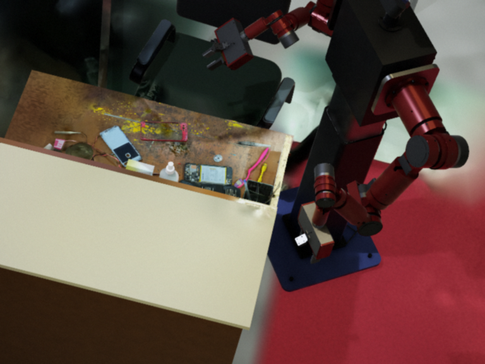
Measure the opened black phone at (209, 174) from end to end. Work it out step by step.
Physical size ≈ 15.6 cm
Edge pixels: (184, 172), (232, 176)
Size in pixels = sqrt((232 - 184)^2 + (176 - 172)^2) = 48 px
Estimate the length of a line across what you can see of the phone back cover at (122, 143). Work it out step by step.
Physical size ≈ 7.1 cm
Edge pixels: (113, 152), (129, 139)
Size in pixels = sqrt((129 - 113)^2 + (152 - 139)^2) = 21 px
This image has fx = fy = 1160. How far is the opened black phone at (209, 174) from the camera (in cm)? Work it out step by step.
Depth = focal length * physical size / size in pixels = 1160 * 15.6 / 48 = 377.0 cm
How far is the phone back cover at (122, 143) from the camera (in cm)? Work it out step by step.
Depth = focal length * physical size / size in pixels = 1160 * 7.1 / 21 = 392.2 cm
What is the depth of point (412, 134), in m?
3.45
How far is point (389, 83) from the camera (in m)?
3.42
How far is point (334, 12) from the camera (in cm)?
363.2
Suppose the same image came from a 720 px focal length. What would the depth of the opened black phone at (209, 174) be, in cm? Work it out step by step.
Depth = focal length * physical size / size in pixels = 720 * 15.6 / 48 = 234.0 cm
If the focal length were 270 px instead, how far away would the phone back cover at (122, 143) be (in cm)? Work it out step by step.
Depth = focal length * physical size / size in pixels = 270 * 7.1 / 21 = 91.3 cm
